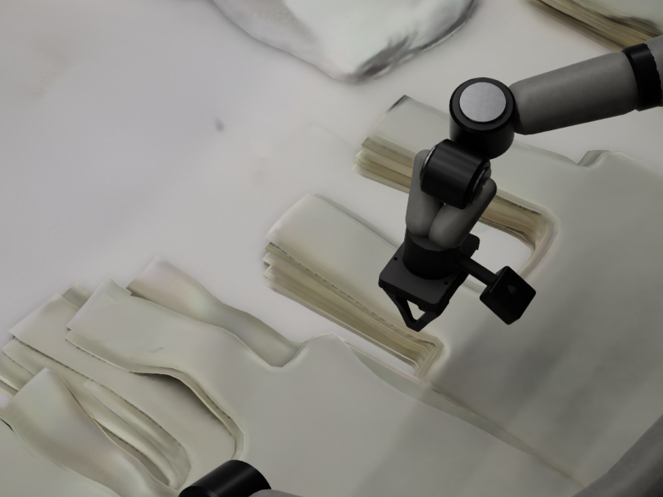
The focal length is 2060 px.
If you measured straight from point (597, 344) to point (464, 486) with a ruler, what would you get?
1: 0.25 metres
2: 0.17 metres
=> 1
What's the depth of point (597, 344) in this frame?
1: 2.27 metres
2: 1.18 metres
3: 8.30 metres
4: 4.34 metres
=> 1
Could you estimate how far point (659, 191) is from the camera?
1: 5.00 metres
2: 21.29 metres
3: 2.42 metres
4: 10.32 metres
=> 3
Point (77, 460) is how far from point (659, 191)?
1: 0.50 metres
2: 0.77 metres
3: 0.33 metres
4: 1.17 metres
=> 2
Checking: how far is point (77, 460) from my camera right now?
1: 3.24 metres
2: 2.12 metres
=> 2
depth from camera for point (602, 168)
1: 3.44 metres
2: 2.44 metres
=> 2
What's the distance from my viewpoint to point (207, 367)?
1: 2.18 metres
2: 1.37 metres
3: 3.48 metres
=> 1
